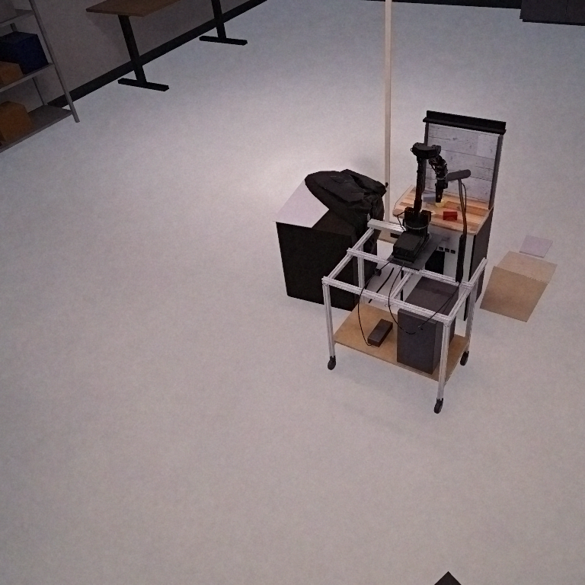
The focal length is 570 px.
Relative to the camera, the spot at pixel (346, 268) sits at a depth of 2.8 m.
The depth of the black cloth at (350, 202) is 2.8 m.
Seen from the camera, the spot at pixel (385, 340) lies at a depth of 2.5 m.
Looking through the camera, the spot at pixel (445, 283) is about 2.3 m away.
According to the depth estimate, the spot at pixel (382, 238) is 3.4 m from the camera.
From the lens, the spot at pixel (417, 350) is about 2.3 m away.
